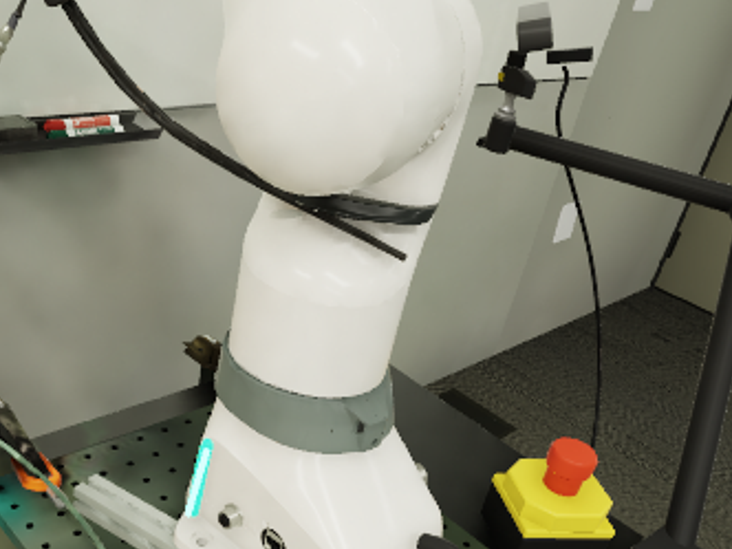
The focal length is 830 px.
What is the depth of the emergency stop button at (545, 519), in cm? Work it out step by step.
Actual size ≈ 9.8 cm
Endpoints: (498, 545), (604, 489)
Size in pixels = √((604 − 498)² + (545 − 489)²) = 120 px
Distance from the camera = focal length × actual size ÷ size in pixels = 830 × 9.8 ÷ 120 = 67.8 cm
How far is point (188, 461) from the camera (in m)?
0.714
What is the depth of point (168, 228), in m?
1.503
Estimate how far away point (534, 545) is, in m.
0.662
